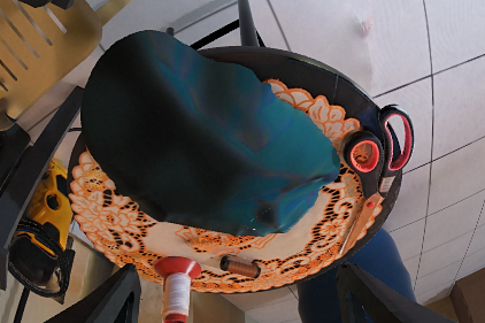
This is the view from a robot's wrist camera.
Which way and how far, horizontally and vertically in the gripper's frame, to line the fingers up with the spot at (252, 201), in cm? right: 2.4 centimetres, down: 8.9 centimetres
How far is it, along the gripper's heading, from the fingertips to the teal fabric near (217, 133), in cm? around 16.7 centimetres
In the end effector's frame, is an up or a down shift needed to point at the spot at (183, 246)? down
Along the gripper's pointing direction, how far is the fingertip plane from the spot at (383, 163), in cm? around 18.4 centimetres
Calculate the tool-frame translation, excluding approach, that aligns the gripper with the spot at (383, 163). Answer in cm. right: 16.9 centimetres, down: 3.8 centimetres
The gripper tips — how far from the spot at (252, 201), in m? around 0.211 metres
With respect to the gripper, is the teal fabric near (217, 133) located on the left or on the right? left
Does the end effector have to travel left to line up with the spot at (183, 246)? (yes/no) yes
